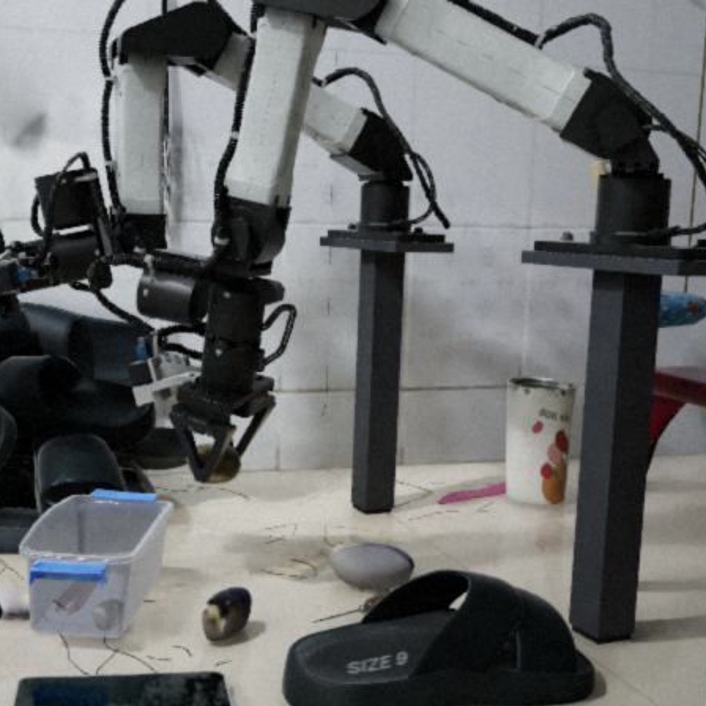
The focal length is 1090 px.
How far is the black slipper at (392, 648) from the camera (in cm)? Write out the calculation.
Physical size ≈ 24.1 cm
Opposite edges: (285, 660), (570, 630)
Apparent size = √((570 - 285)² + (660 - 630)²) = 287 px
Depth = focal length · physical size / apparent size = 1090 · 24.1 / 287 = 91.5 cm
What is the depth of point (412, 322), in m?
1.689
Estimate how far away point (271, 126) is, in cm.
104.1
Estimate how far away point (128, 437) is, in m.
1.353
